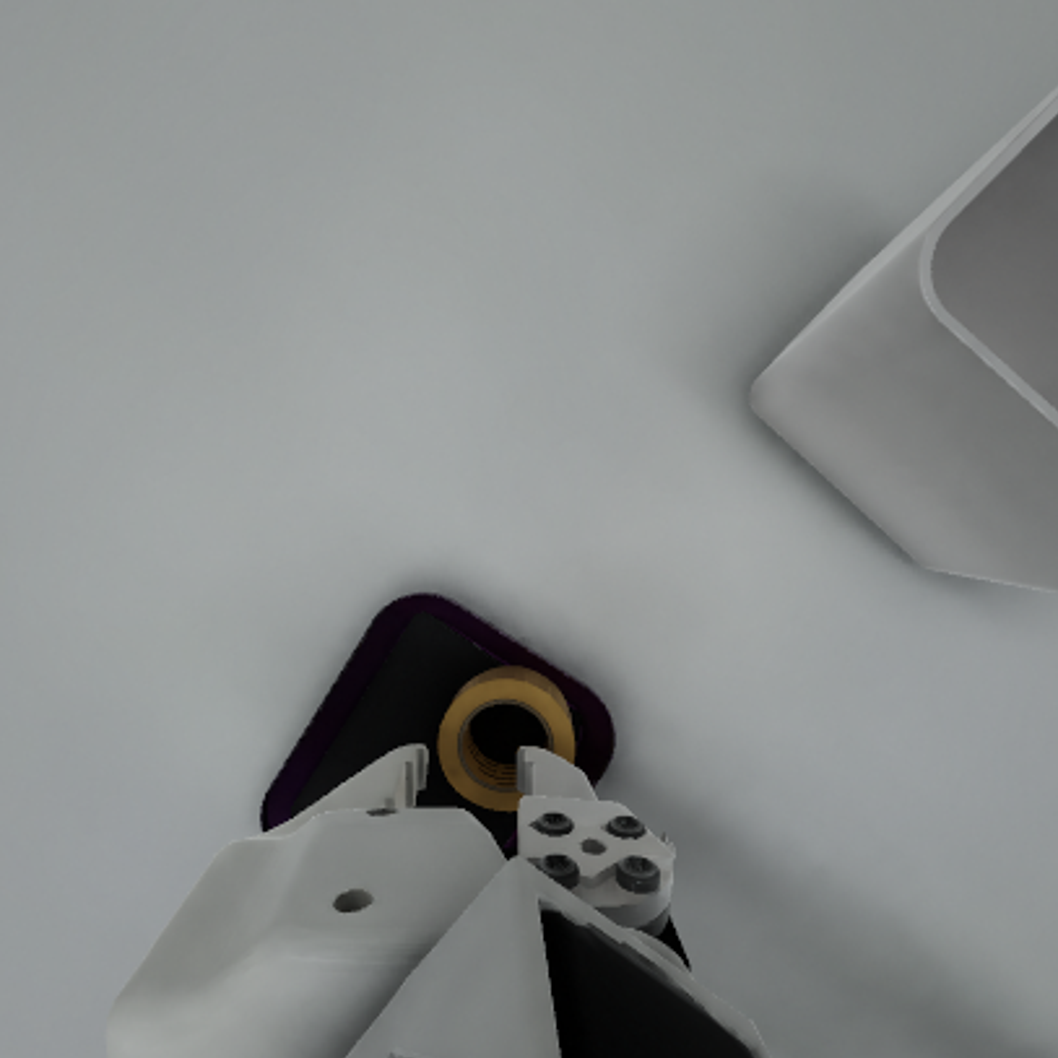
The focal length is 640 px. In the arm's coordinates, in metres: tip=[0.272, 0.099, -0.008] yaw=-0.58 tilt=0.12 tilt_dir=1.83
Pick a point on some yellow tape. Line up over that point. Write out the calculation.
Yellow tape: at (456, 744)
Spot straight below the gripper: (494, 706)
Offset right in the picture ≈ -0.011 m
Offset up in the picture ≈ -0.007 m
Picture right, in the arm's axes = (cos(yaw), sin(yaw)) = (cos(-0.58), sin(-0.58)) = (0.836, -0.548)
Picture up, in the arm's axes = (-sin(yaw), cos(yaw)) = (0.548, 0.836)
Move = offset right · picture right + offset up · picture up = -0.011 · (0.836, -0.548) + (-0.007) · (0.548, 0.836) = (-0.013, 0.000) m
New position = tip + move = (0.272, 0.099) + (-0.013, 0.000) = (0.259, 0.099) m
Length of the move = √((-0.013)² + 0.000²) = 0.013 m
Lined up to begin with (within 0.02 m)? 0.013 < 0.02, so yes
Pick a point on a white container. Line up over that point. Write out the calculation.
White container: at (1033, 336)
Spot straight below the gripper: (494, 706)
Offset right in the picture ≈ 0.144 m
Offset up in the picture ≈ 0.109 m
Picture right, in the arm's axes = (cos(yaw), sin(yaw)) = (cos(-0.58), sin(-0.58)) = (0.836, -0.548)
Picture up, in the arm's axes = (-sin(yaw), cos(yaw)) = (0.548, 0.836)
Move = offset right · picture right + offset up · picture up = 0.144 · (0.836, -0.548) + 0.109 · (0.548, 0.836) = (0.180, 0.012) m
New position = tip + move = (0.272, 0.099) + (0.180, 0.012) = (0.452, 0.111) m
Length of the move = √(0.180² + 0.012²) = 0.180 m
Lined up to begin with (within 0.02 m)? 0.180 ≥ 0.02, so no
